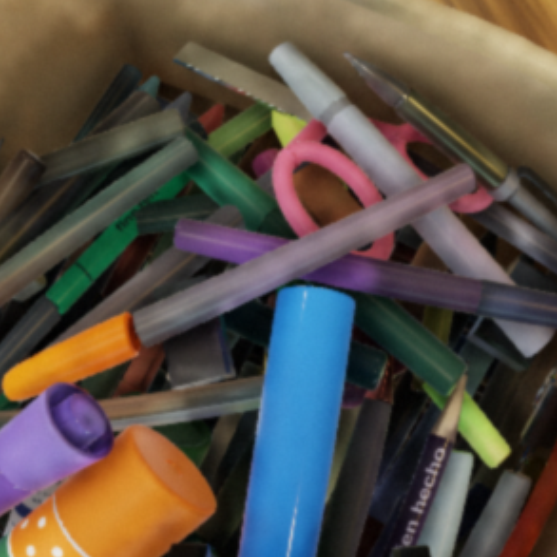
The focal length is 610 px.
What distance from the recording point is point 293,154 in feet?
0.503

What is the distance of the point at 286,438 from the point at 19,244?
88mm

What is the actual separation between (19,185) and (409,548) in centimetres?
13.0

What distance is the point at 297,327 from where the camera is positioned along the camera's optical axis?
133mm

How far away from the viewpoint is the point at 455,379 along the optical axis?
0.141 meters

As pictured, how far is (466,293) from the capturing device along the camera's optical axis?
0.468 feet

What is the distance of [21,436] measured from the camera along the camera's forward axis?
11.7 centimetres

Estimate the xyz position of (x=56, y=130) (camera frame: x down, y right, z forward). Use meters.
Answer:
(-0.049, -0.077, 0.196)

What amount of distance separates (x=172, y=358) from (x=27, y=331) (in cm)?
4.4

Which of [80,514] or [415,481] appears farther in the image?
[415,481]

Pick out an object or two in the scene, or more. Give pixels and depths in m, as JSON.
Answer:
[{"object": "patterned pencil", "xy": [407, 529], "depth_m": 0.140}, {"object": "orange-capped pen", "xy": [307, 249], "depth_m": 0.136}, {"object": "flat beige-grey strip", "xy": [215, 67], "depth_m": 0.182}]

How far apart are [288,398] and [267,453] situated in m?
0.013

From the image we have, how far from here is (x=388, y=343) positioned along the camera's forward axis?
147 millimetres

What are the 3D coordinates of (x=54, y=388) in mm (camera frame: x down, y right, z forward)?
(24, -47, 121)

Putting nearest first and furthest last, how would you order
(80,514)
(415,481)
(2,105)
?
(80,514) → (415,481) → (2,105)

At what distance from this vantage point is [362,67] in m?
0.149

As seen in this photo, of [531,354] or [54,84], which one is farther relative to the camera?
[54,84]

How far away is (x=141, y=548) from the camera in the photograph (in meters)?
0.119
